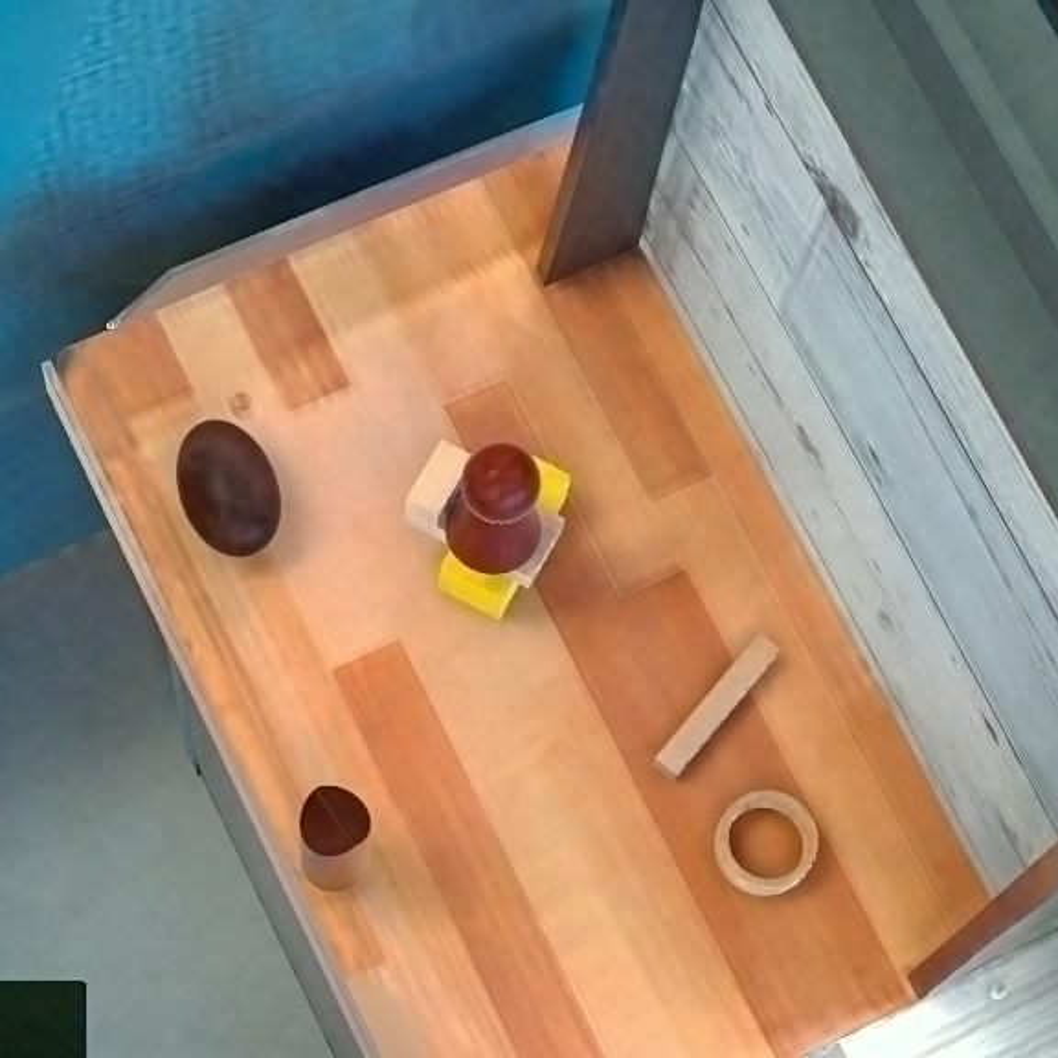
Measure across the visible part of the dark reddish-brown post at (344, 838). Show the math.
Physical size: about 2.7 cm
Opposite edges: (299, 838), (370, 838)
Size in pixels = 370 - 299 = 71 px
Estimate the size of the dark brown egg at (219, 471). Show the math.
Physical size: about 5.8 cm
Opposite edges: (196, 425), (260, 552)
Size in pixels = sqrt((260 - 196)^2 + (552 - 425)^2) = 142 px
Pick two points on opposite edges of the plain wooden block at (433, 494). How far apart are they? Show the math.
Physical size: about 3.8 cm
Opposite edges: (424, 530), (447, 440)
Size in pixels = sqrt((447 - 424)^2 + (530 - 440)^2) = 93 px
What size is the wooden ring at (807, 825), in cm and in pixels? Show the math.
Physical size: about 4.2 cm
Opposite edges: (765, 789), (765, 894)
Size in pixels = 894 - 789 = 105 px
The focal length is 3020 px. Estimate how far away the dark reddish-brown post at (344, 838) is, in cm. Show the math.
Depth = focal length * physical size / size in pixels = 3020 * 2.7 / 71 = 114.8 cm
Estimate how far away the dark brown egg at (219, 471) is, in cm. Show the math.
Depth = focal length * physical size / size in pixels = 3020 * 5.8 / 142 = 123.4 cm
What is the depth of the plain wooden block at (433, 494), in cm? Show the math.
Depth = focal length * physical size / size in pixels = 3020 * 3.8 / 93 = 123.4 cm
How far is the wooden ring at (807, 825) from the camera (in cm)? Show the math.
Depth = focal length * physical size / size in pixels = 3020 * 4.2 / 105 = 120.8 cm
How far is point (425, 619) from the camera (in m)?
1.229
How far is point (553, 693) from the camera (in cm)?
122.6
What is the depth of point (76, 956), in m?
1.703
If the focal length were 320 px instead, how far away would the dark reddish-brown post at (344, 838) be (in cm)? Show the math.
Depth = focal length * physical size / size in pixels = 320 * 2.7 / 71 = 12.2 cm
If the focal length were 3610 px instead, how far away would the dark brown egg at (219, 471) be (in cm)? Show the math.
Depth = focal length * physical size / size in pixels = 3610 * 5.8 / 142 = 147.5 cm
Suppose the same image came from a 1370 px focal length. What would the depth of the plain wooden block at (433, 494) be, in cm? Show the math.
Depth = focal length * physical size / size in pixels = 1370 * 3.8 / 93 = 56.0 cm
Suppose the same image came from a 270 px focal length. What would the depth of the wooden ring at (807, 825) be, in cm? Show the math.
Depth = focal length * physical size / size in pixels = 270 * 4.2 / 105 = 10.8 cm
